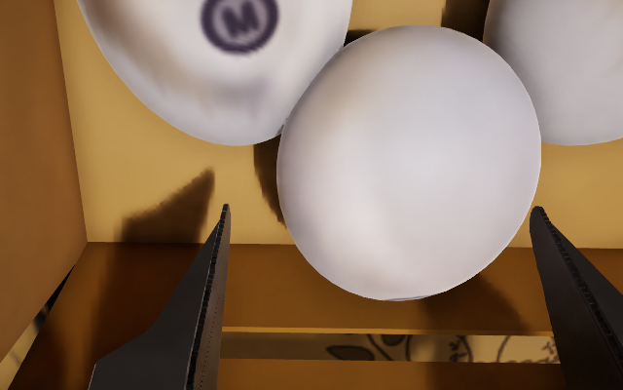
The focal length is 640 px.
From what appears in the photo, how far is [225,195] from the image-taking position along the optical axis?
0.468ft

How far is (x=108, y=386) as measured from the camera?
7.2cm

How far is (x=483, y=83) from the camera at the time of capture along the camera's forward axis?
8.8cm

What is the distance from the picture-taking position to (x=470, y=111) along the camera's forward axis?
86 millimetres

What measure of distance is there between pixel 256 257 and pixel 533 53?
0.073 meters

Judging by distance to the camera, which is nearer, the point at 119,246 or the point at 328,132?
the point at 328,132

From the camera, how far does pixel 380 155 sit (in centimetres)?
8.7

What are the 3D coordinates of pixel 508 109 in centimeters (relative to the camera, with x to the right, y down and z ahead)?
(2.8, -1.2, 8.9)

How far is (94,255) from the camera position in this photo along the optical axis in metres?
0.143

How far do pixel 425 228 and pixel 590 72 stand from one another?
35 millimetres

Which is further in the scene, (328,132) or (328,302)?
(328,302)

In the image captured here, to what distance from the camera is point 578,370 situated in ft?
0.288

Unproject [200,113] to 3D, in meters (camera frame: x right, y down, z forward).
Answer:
(-0.017, -0.013, 0.098)

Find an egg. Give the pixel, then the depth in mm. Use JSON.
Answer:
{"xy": [442, 117], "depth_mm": 86}

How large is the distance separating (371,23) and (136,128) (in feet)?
0.178

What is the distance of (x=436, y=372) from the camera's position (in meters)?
0.114

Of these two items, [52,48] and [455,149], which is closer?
[455,149]

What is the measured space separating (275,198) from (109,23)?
62mm
